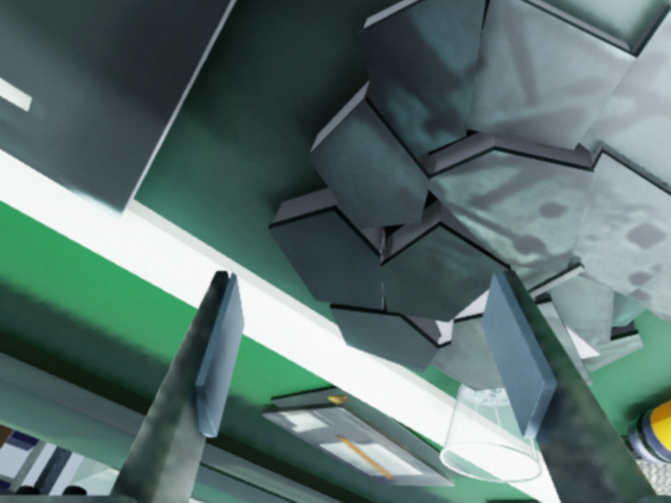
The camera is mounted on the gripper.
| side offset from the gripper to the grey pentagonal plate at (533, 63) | 2.0 inches to the right. |
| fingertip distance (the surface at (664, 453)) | 9.6 inches. |
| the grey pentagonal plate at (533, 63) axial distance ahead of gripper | 1.4 inches. |
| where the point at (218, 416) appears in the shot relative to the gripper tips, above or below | Below. |
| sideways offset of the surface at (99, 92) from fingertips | 3.9 inches to the left. |
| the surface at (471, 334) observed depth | 9.7 inches. |
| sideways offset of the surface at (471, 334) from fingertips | 2.5 inches to the right. |
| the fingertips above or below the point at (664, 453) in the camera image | Above. |
